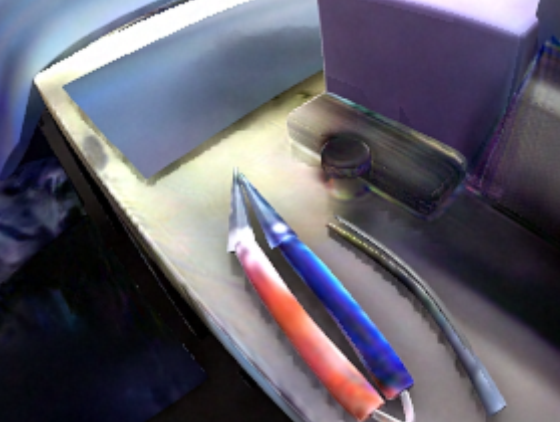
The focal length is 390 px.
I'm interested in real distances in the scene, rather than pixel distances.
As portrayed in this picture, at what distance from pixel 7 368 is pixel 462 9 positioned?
0.69 m

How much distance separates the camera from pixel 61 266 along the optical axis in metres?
0.47

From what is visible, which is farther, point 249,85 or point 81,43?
point 81,43

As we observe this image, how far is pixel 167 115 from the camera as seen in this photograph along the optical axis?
0.24 metres

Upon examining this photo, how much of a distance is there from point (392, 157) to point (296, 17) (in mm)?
237

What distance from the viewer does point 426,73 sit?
0.503 ft

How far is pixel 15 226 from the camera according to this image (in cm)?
44.2

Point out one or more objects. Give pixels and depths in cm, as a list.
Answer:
- thread snips (376, 354): 11.9 cm

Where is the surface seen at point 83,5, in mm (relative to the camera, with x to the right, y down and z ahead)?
(-256, -269, 419)

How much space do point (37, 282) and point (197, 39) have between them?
0.38m

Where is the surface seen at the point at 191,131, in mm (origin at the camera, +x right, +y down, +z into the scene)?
(-52, -47, 225)

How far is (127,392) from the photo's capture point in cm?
71.1

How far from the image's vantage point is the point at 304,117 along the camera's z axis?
0.645 feet

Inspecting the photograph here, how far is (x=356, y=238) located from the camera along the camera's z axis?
0.16 meters

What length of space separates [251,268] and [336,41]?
119 millimetres

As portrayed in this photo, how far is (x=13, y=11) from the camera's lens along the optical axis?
435 mm

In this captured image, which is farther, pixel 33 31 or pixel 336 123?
pixel 33 31

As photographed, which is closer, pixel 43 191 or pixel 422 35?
pixel 422 35
